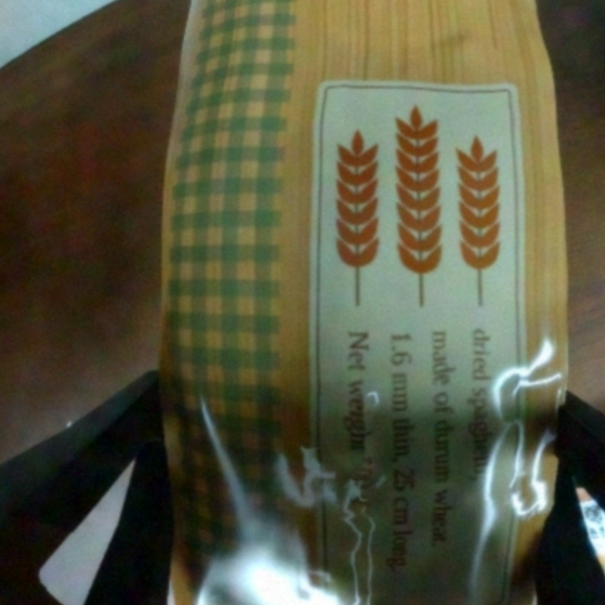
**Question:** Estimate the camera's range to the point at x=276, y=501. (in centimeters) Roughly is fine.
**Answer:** Approximately 8 centimeters.

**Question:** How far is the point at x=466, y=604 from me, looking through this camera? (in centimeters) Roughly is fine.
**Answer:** It's roughly 7 centimeters from the lens.

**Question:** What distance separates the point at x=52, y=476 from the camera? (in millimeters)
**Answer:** It's about 57 millimeters away.

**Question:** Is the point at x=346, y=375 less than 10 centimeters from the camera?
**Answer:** Yes.

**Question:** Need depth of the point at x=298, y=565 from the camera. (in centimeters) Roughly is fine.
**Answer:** Its depth is about 8 centimeters.

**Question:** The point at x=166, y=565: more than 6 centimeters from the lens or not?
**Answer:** Yes.

